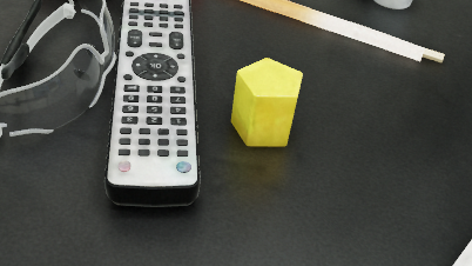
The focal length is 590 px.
The real-world width of the yellow pentagon block at x=257, y=90 is close to 4.0cm.
